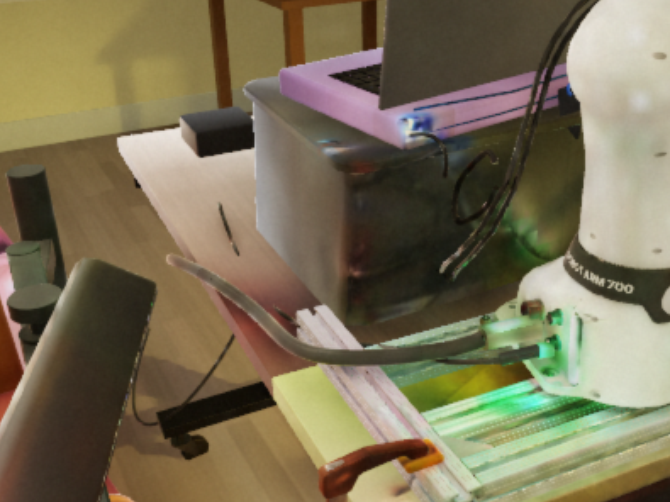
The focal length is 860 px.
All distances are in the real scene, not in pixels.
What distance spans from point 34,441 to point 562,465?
60.8cm

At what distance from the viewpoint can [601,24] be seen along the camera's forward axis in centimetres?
63.5

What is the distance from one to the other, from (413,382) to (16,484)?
0.719 metres

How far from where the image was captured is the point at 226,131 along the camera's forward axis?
1.547 meters

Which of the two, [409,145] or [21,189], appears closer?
[21,189]

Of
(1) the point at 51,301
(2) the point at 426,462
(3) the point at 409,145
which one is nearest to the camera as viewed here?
(1) the point at 51,301

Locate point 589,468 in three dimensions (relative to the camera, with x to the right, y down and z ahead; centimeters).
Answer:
(23.4, 20.0, 78.6)

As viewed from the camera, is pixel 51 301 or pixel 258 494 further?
pixel 258 494

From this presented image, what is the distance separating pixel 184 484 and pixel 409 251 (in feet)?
3.620

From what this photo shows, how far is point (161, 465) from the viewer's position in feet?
6.455

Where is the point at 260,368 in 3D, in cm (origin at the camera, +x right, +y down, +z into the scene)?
(-8.5, 13.5, 99.5)

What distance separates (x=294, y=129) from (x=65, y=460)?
0.820 meters

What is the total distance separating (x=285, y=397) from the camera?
3.018ft

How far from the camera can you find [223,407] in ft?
6.412

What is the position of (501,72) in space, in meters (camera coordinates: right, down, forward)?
(0.203, -0.218, 1.050)

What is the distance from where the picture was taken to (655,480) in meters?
0.821

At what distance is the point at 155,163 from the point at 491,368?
83.7cm

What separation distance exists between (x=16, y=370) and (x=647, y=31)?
1.153 m

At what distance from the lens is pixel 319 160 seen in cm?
102.0

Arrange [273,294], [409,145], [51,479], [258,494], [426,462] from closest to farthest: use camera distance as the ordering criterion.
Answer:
1. [51,479]
2. [426,462]
3. [409,145]
4. [273,294]
5. [258,494]

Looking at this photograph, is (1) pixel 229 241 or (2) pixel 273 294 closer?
(2) pixel 273 294

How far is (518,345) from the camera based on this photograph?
2.947 feet

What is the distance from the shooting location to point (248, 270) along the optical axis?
3.879 feet
